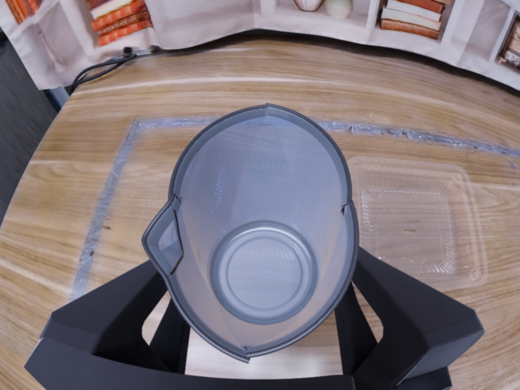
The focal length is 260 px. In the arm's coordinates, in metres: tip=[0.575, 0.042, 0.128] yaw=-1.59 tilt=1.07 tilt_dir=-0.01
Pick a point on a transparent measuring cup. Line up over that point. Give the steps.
Transparent measuring cup: at (231, 254)
Spot straight below the gripper: (263, 264)
Gap right in the image ≈ -0.021 m
Gap up in the image ≈ 0.006 m
Image right, in the arm's axes = (cos(yaw), sin(yaw)) = (cos(-1.59), sin(-1.59)) = (-0.019, -1.000)
Image up, in the arm's axes = (-sin(yaw), cos(yaw)) = (1.000, -0.019)
Move = gap right * image right + gap up * image up = -0.021 * (-0.019, -1.000) + 0.006 * (1.000, -0.019) = (0.006, 0.021) m
New position = tip + move = (0.575, 0.042) + (0.006, 0.021) = (0.581, 0.063) m
Distance to move = sqrt(0.006^2 + 0.021^2) = 0.022 m
Lined up before moving (within 0.02 m)? 0.022 >= 0.02, so no
